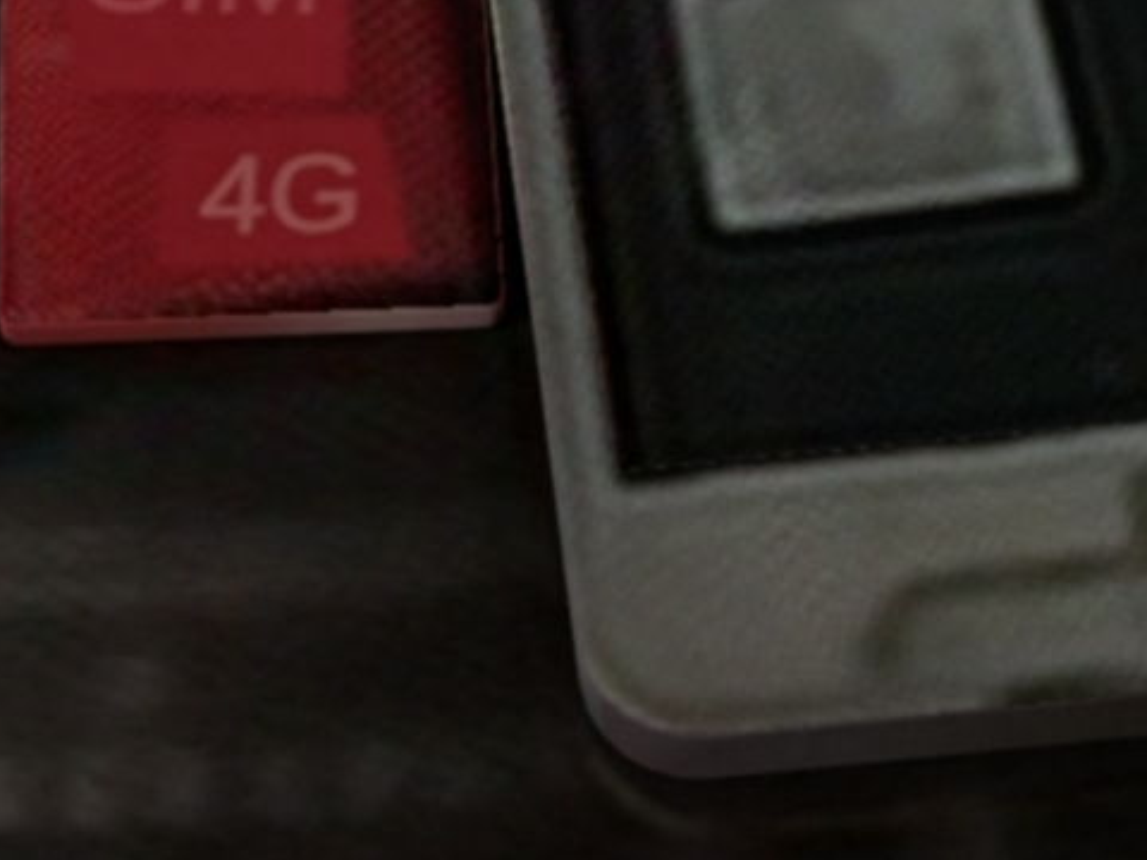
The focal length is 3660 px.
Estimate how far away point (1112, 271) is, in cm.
29.3
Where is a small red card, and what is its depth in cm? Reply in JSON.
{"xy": [254, 96], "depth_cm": 30.5}
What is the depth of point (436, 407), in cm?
29.8
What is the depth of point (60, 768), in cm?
28.2
